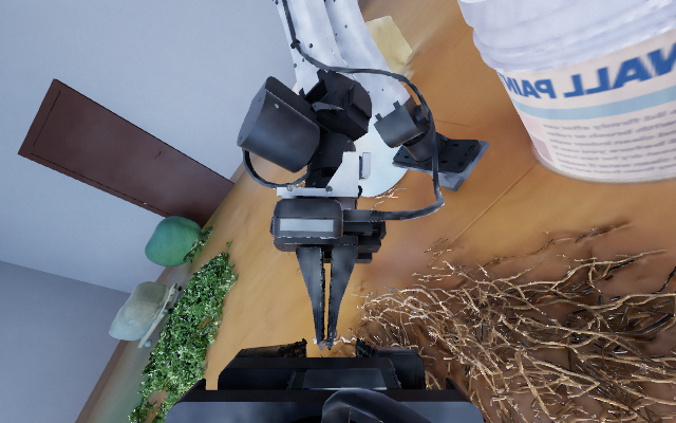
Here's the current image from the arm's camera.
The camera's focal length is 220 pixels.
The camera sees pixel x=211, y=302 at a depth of 1330 millimeters.
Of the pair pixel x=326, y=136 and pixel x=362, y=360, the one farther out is pixel x=326, y=136.
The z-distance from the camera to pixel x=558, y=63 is 239 millimeters.
